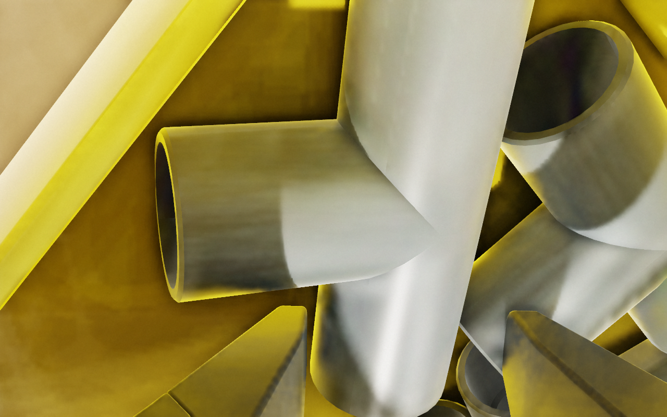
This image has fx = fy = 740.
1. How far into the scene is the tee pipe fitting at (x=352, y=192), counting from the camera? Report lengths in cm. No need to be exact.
Somewhere near 9 centimeters.
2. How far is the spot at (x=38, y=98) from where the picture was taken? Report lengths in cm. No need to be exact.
I'd estimate 9 centimeters.
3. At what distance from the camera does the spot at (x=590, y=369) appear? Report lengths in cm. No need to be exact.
Roughly 9 centimeters.
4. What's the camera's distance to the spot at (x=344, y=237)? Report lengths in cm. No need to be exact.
Looks like 9 centimeters.
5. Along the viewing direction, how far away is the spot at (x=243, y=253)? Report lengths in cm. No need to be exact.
8 centimeters or so.
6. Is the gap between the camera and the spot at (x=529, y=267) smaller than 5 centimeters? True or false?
false
